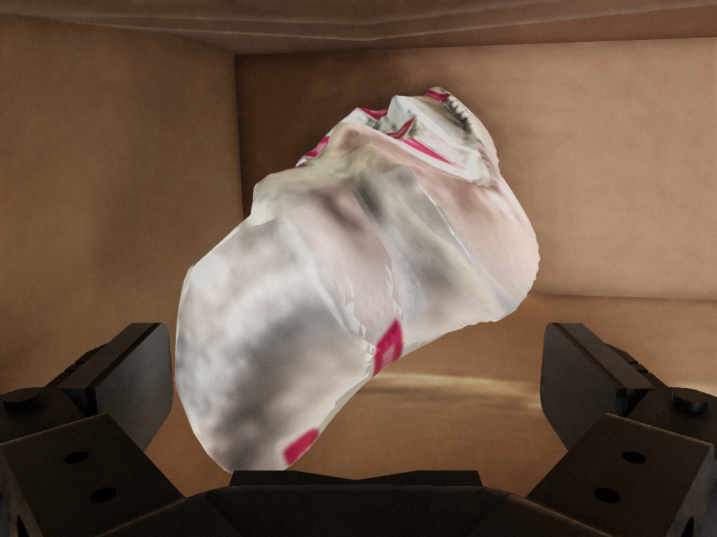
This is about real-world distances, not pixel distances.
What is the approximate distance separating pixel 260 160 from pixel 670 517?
9.10 inches

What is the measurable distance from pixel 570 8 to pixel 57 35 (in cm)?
11.7

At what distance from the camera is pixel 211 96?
9.16 inches

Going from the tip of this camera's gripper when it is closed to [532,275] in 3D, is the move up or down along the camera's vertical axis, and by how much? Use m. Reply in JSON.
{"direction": "up", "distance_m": 0.019}

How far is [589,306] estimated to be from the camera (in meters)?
0.24

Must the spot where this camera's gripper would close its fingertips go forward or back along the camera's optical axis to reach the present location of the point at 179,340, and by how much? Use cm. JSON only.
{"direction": "back", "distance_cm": 2.3}

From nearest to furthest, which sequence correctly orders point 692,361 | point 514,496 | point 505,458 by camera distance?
point 514,496, point 505,458, point 692,361

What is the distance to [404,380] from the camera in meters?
0.19

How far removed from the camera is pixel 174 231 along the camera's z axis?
0.656 ft

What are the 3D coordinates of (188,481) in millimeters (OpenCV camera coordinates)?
(-44, 55, 149)

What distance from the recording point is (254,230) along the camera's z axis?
109 mm

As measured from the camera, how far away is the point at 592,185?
240 mm

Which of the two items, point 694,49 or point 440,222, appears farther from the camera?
point 694,49

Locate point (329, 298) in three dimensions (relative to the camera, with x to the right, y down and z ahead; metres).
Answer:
(-0.005, 0.005, 0.105)

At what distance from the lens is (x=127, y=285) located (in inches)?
6.82

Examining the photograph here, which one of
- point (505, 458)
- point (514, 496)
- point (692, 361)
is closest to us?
point (514, 496)

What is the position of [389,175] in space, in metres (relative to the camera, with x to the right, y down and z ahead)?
(0.006, -0.017, 0.108)

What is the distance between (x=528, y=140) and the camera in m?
0.24

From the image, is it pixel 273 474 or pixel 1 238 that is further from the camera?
pixel 1 238

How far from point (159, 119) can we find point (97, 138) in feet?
0.13

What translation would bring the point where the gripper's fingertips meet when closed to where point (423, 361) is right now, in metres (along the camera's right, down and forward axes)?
(0.023, 0.012, 0.061)

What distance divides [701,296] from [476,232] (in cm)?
18.5

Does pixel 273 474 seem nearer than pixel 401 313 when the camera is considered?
Yes

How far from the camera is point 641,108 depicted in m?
0.23

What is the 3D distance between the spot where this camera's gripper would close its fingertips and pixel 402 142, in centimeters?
5.3

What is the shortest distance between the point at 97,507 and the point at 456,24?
10.6 centimetres

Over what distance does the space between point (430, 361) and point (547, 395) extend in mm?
72
